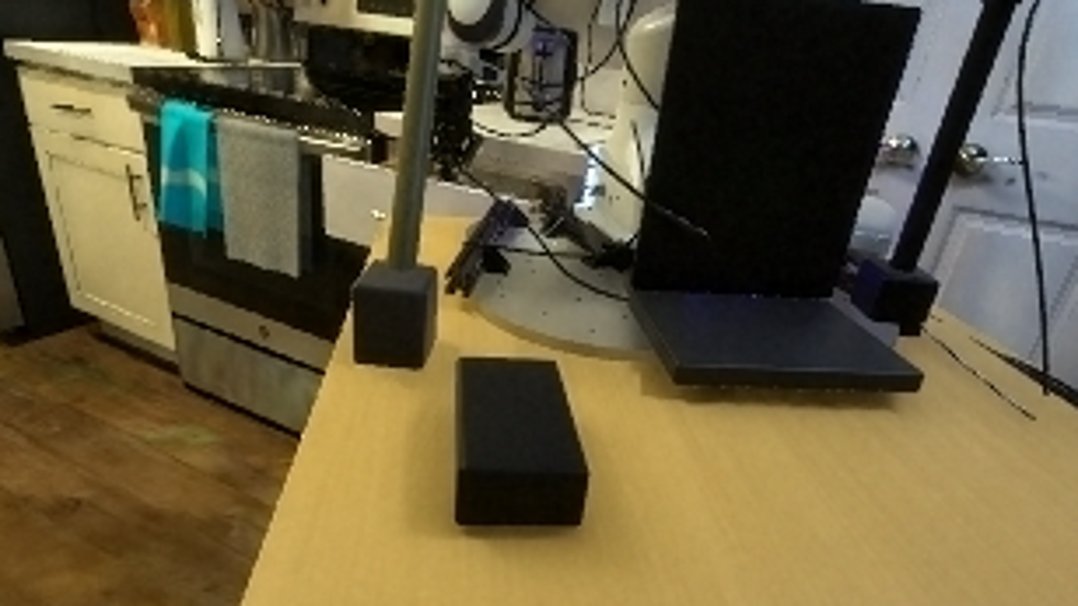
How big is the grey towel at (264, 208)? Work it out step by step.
Physical size: about 31.8 cm
Edge pixels: (264, 126), (264, 268)
Size in pixels = 268 - 126 = 142 px
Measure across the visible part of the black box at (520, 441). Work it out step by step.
Physical size: about 7.4 cm
Edge pixels: (455, 441), (581, 441)
Size in pixels = 581 - 455 = 126 px
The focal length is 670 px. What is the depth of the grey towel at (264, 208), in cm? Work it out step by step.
Depth = focal length * physical size / size in pixels = 670 * 31.8 / 142 = 150.0 cm
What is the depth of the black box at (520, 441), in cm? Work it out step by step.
Depth = focal length * physical size / size in pixels = 670 * 7.4 / 126 = 39.3 cm
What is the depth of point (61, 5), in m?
2.013
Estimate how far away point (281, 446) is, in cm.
186.8
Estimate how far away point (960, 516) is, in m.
0.438
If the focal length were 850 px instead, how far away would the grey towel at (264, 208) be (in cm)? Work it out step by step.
Depth = focal length * physical size / size in pixels = 850 * 31.8 / 142 = 190.4 cm
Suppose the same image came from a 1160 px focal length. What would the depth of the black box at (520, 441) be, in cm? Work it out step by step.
Depth = focal length * physical size / size in pixels = 1160 * 7.4 / 126 = 68.1 cm
